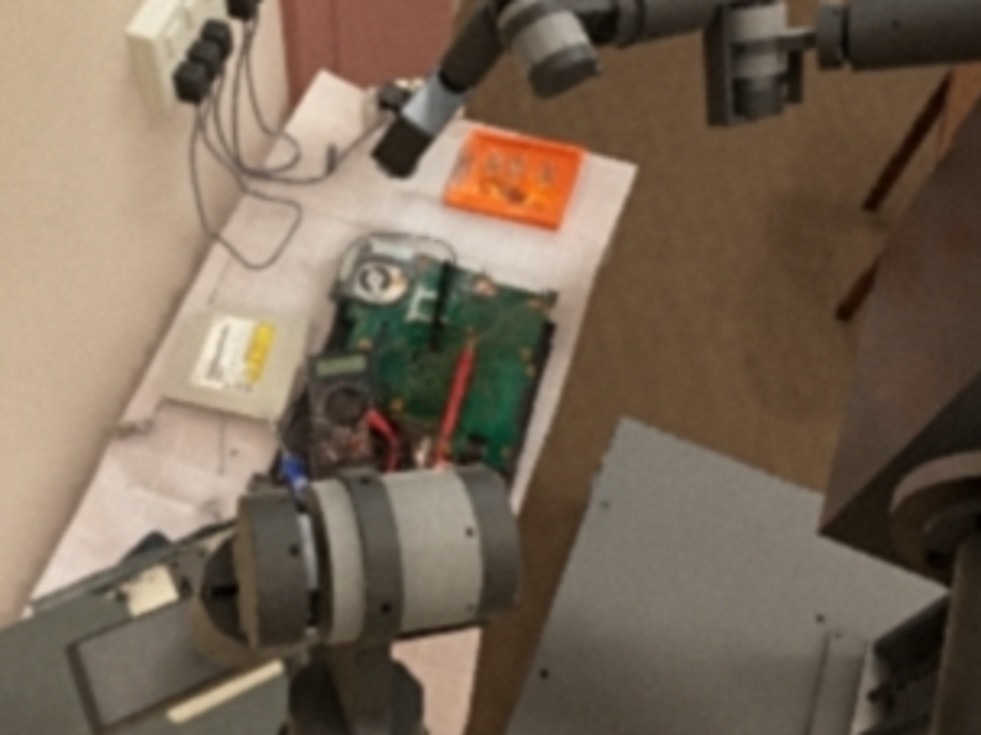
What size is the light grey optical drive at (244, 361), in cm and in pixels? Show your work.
Physical size ≈ 13.0 cm
Edges: (178, 347), (297, 373)
Size in pixels = sqrt((297 - 178)^2 + (373 - 347)^2) = 122 px
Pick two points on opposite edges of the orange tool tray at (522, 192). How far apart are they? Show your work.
Physical size ≈ 14.0 cm
Edges: (456, 163), (572, 191)
Size in pixels = sqrt((572 - 456)^2 + (191 - 163)^2) = 119 px
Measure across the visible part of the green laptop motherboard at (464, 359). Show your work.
Physical size ≈ 19.0 cm
Edges: (356, 328), (530, 379)
Size in pixels = sqrt((530 - 356)^2 + (379 - 328)^2) = 181 px
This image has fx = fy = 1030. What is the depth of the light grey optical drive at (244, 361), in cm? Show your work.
Depth = focal length * physical size / size in pixels = 1030 * 13.0 / 122 = 109.8 cm
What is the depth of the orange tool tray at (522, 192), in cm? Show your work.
Depth = focal length * physical size / size in pixels = 1030 * 14.0 / 119 = 121.2 cm
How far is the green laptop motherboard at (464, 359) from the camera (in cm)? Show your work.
Depth = focal length * physical size / size in pixels = 1030 * 19.0 / 181 = 108.1 cm
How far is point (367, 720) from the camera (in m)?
0.400
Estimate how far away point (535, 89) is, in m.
0.858
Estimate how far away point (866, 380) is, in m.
0.750
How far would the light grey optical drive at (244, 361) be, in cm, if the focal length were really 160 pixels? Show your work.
Depth = focal length * physical size / size in pixels = 160 * 13.0 / 122 = 17.0 cm
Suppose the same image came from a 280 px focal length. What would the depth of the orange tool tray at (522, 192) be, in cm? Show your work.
Depth = focal length * physical size / size in pixels = 280 * 14.0 / 119 = 32.9 cm
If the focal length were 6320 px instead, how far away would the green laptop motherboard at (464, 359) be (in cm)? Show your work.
Depth = focal length * physical size / size in pixels = 6320 * 19.0 / 181 = 663.4 cm
